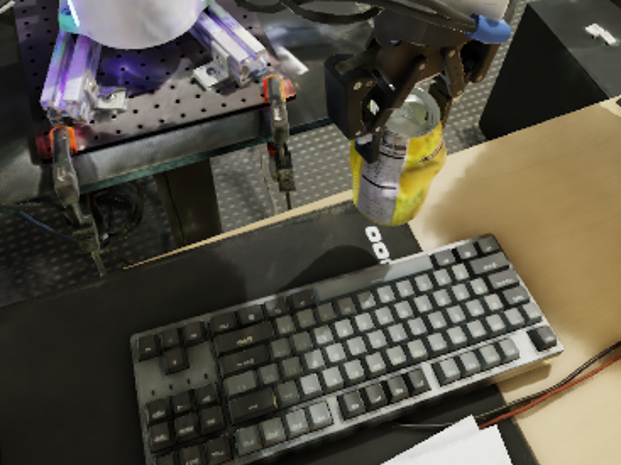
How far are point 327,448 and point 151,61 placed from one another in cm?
51.9

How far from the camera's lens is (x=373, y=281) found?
53.7 centimetres

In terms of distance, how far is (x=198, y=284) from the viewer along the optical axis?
1.851 ft

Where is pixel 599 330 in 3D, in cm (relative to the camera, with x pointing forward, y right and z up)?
(55.0, 27.8, -9.3)

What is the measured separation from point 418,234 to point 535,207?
13.8 cm

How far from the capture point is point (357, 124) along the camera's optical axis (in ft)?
1.245

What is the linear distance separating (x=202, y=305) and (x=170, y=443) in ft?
0.425

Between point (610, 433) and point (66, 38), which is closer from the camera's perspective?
point (610, 433)

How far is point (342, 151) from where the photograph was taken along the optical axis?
162.7 cm

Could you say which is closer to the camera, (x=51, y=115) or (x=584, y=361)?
(x=584, y=361)

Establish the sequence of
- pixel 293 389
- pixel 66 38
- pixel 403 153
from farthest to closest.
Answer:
pixel 66 38 > pixel 293 389 > pixel 403 153

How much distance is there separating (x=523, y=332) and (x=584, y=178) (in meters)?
0.229

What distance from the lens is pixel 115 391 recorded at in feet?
1.685

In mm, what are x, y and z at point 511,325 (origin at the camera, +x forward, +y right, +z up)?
(511, 179, -81)

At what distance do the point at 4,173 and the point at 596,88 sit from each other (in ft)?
3.595

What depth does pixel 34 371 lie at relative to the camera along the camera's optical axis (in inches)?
20.53

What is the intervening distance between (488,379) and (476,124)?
4.329 ft

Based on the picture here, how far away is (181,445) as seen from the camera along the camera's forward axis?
1.536 feet

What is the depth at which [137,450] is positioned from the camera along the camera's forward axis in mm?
490

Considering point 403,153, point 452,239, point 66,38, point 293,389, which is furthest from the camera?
point 66,38

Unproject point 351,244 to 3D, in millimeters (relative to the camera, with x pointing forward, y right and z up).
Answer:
(589, 43, -11)

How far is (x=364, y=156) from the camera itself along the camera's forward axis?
1.436 feet

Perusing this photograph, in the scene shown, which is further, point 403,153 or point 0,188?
point 0,188
